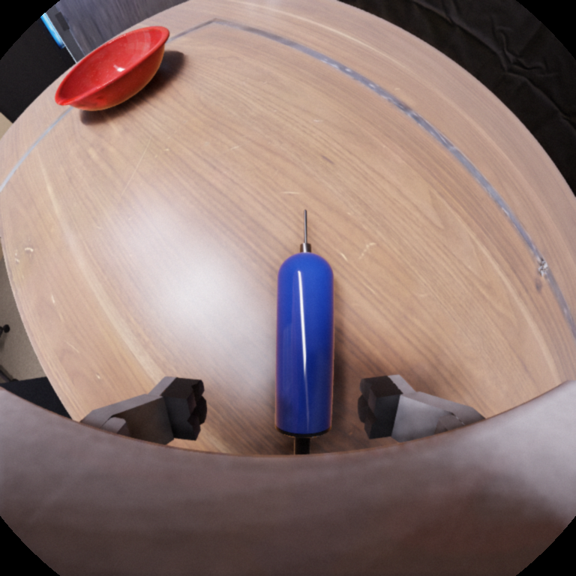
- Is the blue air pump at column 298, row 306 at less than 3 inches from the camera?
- no
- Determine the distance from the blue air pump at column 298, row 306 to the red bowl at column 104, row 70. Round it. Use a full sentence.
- The estimated distance from the red bowl at column 104, row 70 to the blue air pump at column 298, row 306 is 17 inches.
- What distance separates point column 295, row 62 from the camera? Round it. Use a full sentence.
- The depth at point column 295, row 62 is 9 inches.
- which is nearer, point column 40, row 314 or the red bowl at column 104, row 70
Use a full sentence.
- Weighing point column 40, row 314 against the red bowl at column 104, row 70 for camera distance, the nearer is point column 40, row 314.
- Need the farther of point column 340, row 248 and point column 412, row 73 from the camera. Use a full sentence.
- In terms of distance to the camera, between point column 340, row 248 and point column 412, row 73 the larger belongs to point column 412, row 73.
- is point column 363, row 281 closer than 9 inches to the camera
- yes
